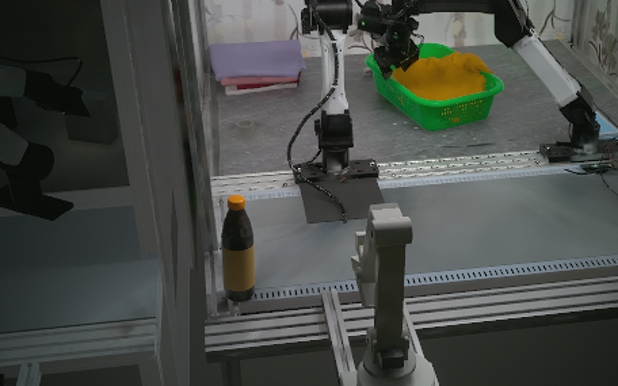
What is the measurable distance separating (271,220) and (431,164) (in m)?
0.448

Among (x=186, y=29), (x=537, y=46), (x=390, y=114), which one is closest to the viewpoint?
(x=186, y=29)

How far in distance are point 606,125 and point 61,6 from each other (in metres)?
1.586

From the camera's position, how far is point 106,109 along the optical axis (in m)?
2.152

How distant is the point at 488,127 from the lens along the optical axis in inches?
87.35

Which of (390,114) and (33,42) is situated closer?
(390,114)

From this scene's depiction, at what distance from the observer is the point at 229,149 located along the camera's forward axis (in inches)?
85.03

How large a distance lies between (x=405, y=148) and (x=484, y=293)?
59.9 cm

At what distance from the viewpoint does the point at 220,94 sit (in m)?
2.450

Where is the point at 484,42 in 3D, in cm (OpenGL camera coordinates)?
(57.3, 49.1, -276.0)

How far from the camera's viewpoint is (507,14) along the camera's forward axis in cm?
191.4

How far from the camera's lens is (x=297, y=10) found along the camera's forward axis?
264.1cm

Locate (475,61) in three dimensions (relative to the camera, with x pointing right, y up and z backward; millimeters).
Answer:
(454, 360, -2315)

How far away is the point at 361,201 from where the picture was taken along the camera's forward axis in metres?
1.910

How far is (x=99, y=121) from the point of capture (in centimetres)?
216.5

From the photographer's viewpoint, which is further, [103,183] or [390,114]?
[390,114]

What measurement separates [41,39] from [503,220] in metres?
1.521
